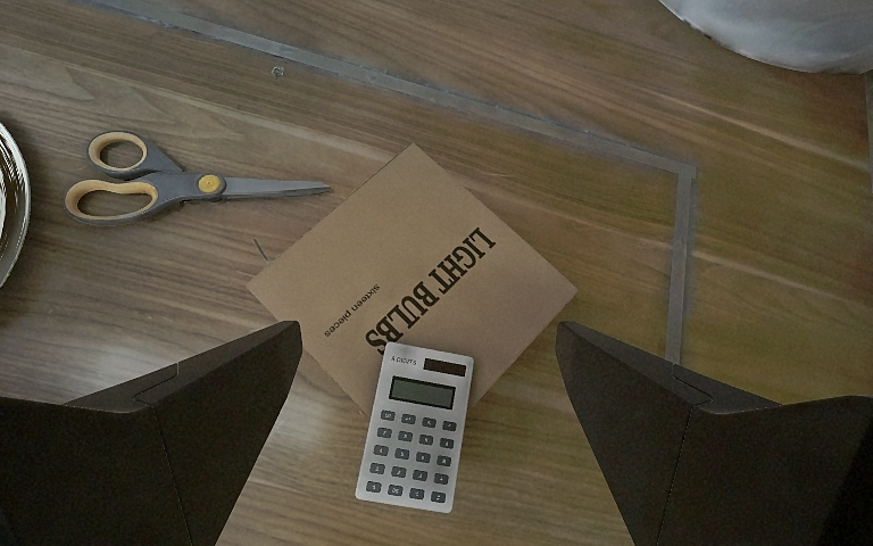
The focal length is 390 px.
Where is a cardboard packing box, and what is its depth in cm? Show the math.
Pixel: (457, 262)
Endpoints: (335, 207), (497, 379)
Span in the image = √((497 − 335)² + (379 − 207)²) = 236 px
True span ≈ 15.2 cm
Depth = focal length × true span / span in the image = 390 × 15.2 / 236 = 25.1 cm
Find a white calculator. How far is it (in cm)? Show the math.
Pixel: (423, 455)
Endpoints: (370, 419), (462, 435)
Span in the image = √((462 − 370)² + (435 − 419)²) = 93 px
True span ≈ 5.4 cm
Depth = focal length × true span / span in the image = 390 × 5.4 / 93 = 22.6 cm
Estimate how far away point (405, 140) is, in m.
0.373
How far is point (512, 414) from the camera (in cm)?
32.5
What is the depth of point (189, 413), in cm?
6.7
